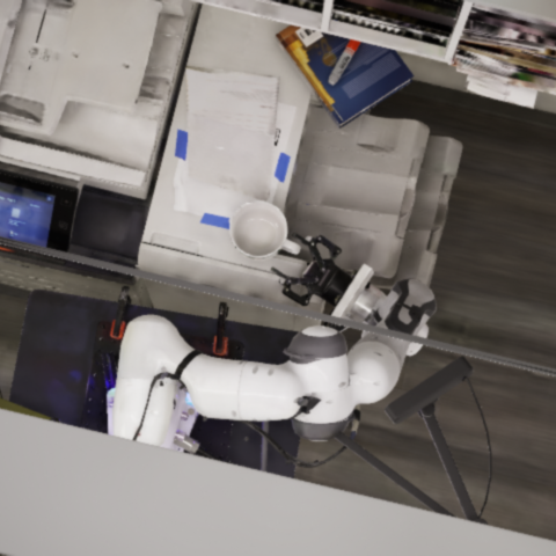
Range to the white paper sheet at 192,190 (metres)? around 4.49 m
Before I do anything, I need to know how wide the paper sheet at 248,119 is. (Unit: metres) around 0.18 m
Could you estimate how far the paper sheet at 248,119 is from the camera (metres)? around 4.51 m
